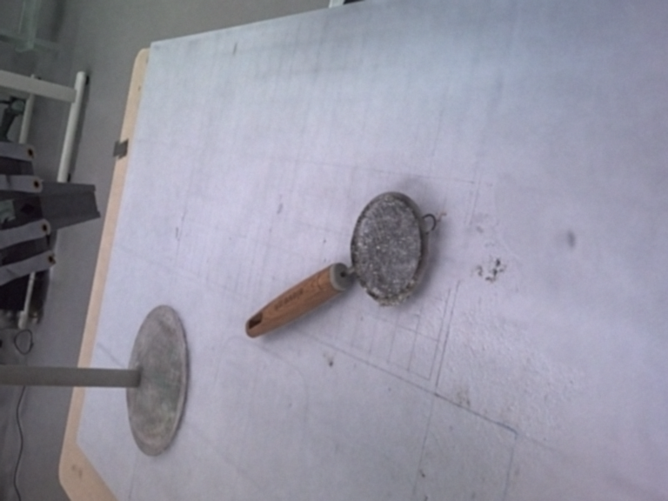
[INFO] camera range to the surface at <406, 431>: 44.0 cm
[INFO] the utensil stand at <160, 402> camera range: 69.9 cm
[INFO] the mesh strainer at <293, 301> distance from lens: 52.7 cm
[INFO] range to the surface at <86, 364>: 98.6 cm
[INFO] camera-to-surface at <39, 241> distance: 45.2 cm
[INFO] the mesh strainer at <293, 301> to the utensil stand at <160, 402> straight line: 24.2 cm
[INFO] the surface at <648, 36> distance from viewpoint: 34.4 cm
